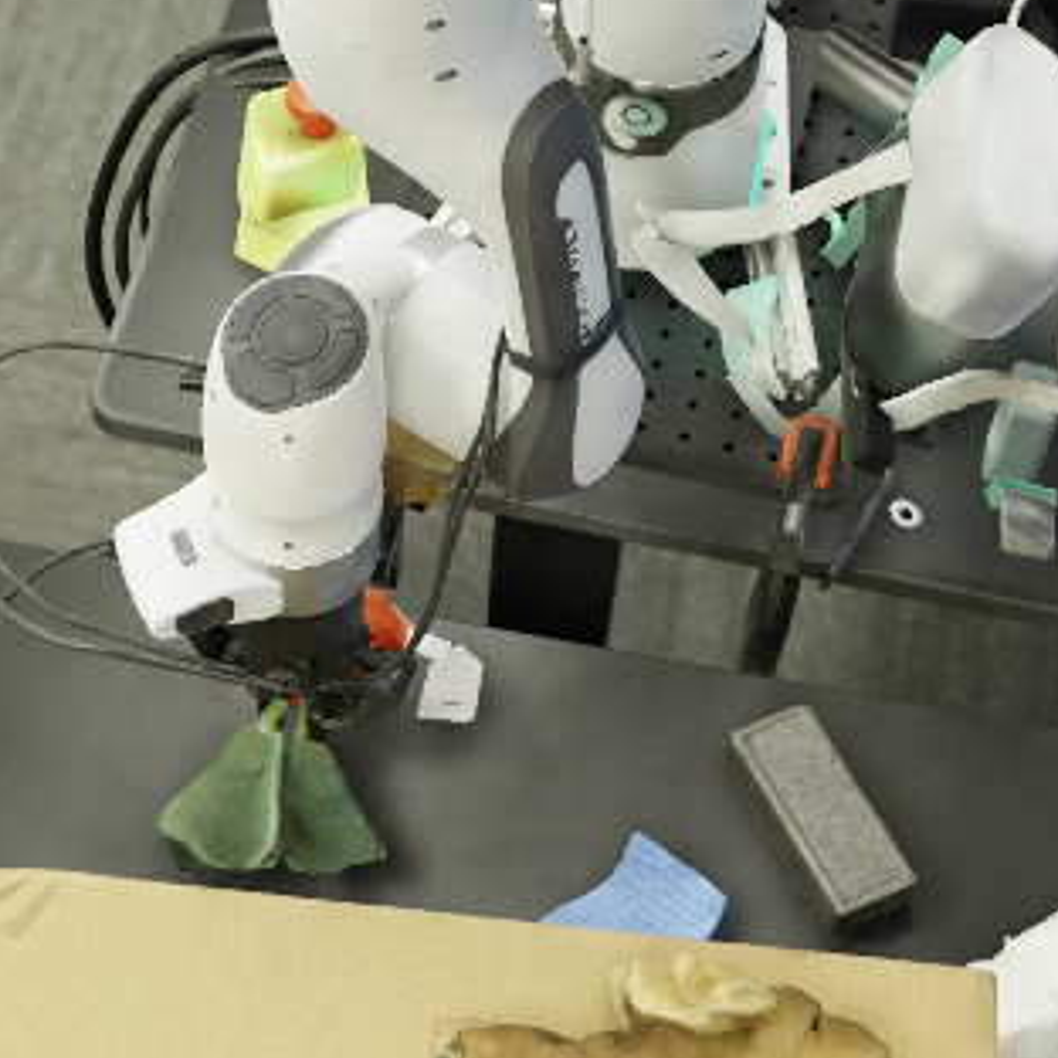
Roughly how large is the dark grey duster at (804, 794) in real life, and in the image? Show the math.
True size ≈ 12.8 cm
Edge pixels: (759, 719), (878, 916)
Size in pixels = sqrt((878 - 759)^2 + (916 - 719)^2) = 230 px
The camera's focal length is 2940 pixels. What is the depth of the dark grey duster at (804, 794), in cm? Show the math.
Distance from the camera = focal length * true size / size in pixels = 2940 * 12.8 / 230 = 163.6 cm
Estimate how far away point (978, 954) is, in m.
1.602
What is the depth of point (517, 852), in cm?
163.4
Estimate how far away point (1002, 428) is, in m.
1.672
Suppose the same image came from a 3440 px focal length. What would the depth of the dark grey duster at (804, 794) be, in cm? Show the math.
Distance from the camera = focal length * true size / size in pixels = 3440 * 12.8 / 230 = 191.4 cm
